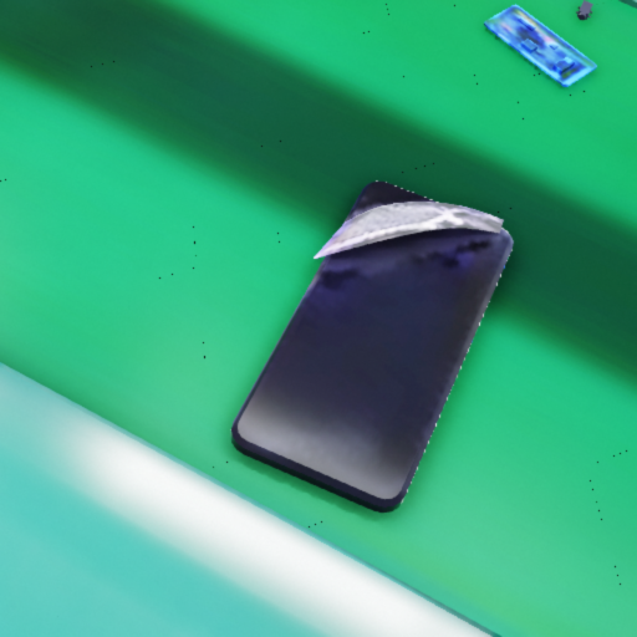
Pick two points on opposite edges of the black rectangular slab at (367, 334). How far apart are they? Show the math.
Physical size: about 8.0 cm
Endpoints: (298, 304), (457, 373)
Size in the image = sqrt((457 - 298)^2 + (373 - 304)^2) = 173 px
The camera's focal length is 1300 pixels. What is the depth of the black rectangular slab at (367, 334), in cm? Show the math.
Distance = focal length * physical size / size in the image = 1300 * 8.0 / 173 = 60.1 cm
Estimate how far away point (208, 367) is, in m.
0.587
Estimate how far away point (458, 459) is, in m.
0.576
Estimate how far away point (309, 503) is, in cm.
55.3
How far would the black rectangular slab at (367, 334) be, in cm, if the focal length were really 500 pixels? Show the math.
Distance = focal length * physical size / size in the image = 500 * 8.0 / 173 = 23.1 cm
